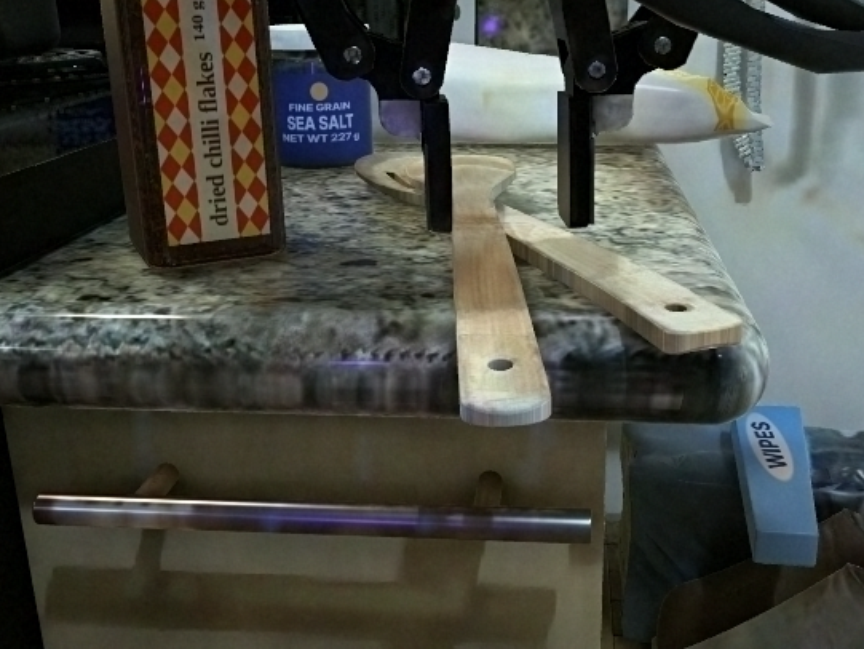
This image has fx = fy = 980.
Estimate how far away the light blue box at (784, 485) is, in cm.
64.4
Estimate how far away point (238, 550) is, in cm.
39.1
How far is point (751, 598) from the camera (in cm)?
70.3
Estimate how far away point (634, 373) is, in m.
0.313
